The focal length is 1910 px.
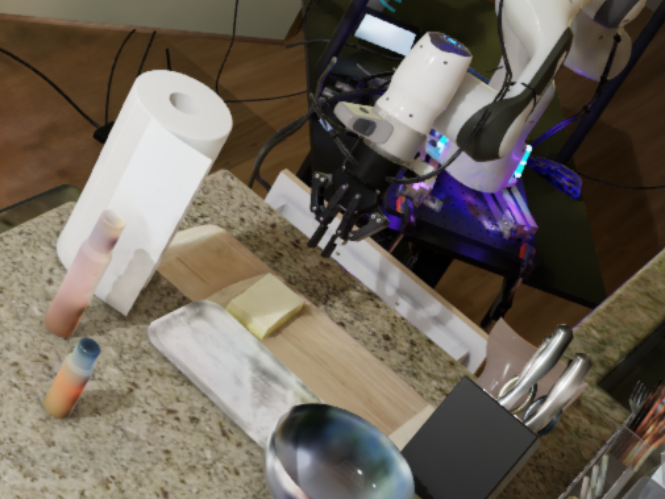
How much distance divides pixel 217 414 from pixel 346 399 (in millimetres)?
324

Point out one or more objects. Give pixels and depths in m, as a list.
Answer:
- sponge (266,316): 2.724 m
- pink bottle (86,277): 2.332 m

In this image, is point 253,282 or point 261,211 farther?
point 261,211

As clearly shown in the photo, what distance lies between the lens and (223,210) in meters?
2.976

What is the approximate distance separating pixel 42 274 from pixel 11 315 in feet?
0.344

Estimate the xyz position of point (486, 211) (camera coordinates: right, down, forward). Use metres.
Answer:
(0.285, -0.071, 3.554)

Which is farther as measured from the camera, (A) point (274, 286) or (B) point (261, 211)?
(B) point (261, 211)

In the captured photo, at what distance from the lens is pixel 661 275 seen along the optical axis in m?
3.452

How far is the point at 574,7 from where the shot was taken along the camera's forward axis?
287.3 centimetres

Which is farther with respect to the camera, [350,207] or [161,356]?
[350,207]

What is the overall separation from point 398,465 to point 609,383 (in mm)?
971

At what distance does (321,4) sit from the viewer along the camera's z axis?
389.4 centimetres

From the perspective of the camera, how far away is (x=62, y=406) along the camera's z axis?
226.6cm

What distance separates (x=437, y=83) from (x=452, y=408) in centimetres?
46.6

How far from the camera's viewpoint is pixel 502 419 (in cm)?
252.7

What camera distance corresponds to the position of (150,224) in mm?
2402

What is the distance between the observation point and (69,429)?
2275 millimetres

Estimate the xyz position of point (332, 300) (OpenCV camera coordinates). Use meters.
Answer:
(0.000, 0.079, 2.928)
